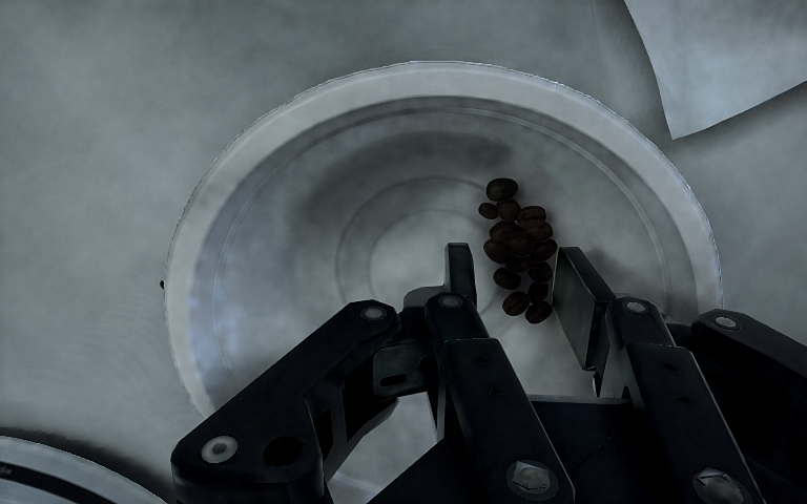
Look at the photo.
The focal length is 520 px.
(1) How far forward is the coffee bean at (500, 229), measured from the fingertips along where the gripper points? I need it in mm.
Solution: 16 mm
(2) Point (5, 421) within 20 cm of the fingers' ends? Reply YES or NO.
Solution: NO
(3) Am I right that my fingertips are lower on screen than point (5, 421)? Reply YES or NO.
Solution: NO
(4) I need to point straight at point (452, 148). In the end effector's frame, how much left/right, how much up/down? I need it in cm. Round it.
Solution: 2 cm left, then 4 cm up
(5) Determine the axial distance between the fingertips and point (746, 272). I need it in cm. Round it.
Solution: 2 cm
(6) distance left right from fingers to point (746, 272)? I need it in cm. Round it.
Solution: 9 cm right
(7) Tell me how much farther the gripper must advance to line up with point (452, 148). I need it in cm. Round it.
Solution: 2 cm
